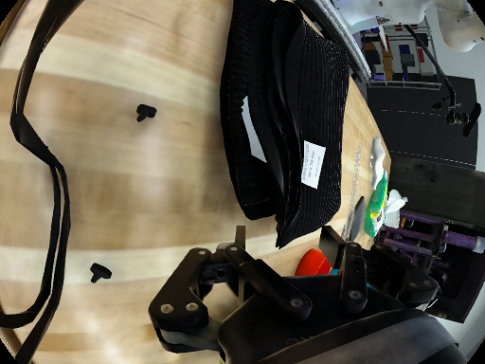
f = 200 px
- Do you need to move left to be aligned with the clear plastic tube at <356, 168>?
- No.
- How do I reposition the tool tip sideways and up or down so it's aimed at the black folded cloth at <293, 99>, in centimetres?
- 0.9 centimeters right and 11.7 centimeters up.
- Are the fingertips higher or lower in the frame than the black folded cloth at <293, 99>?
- In the frame, the fingertips appear lower than the black folded cloth at <293, 99>.
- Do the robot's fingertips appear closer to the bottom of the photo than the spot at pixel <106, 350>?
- No.
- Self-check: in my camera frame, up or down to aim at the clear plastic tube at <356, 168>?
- Up, in the camera frame.
